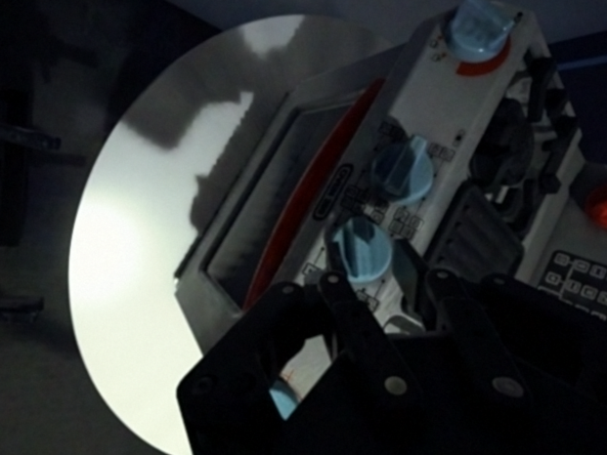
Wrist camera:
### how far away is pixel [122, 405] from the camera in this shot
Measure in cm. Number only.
49.5

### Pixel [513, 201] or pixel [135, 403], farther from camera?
pixel [135, 403]

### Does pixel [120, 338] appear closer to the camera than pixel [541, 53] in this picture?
No.

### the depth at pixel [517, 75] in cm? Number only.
26.5

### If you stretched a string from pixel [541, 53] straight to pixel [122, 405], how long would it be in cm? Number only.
66.8

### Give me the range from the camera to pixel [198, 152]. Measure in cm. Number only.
48.0

